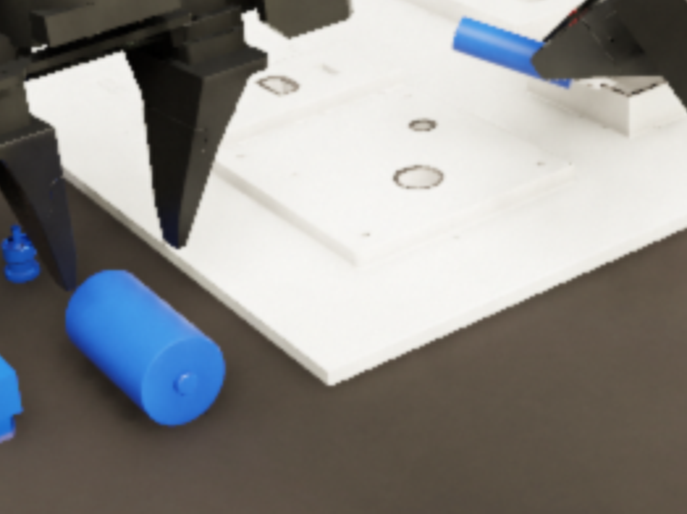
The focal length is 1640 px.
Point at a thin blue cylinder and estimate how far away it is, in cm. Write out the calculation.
Position in the image: (465, 40)
Edges: (453, 31), (530, 57)
Size in the image = sqrt((530 - 453)^2 + (57 - 31)^2) = 81 px
Actual size: about 3.2 cm
Depth = focal length * actual size / size in the image = 1640 * 3.2 / 81 = 64.8 cm
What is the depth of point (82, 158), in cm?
74.8
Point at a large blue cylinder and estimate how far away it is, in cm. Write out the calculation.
Position in the image: (119, 323)
Edges: (81, 284), (208, 406)
Size in the image = sqrt((208 - 81)^2 + (406 - 284)^2) = 176 px
Actual size: about 6.5 cm
Depth = focal length * actual size / size in the image = 1640 * 6.5 / 176 = 60.6 cm
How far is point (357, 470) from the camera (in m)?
0.530
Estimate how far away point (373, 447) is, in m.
0.541
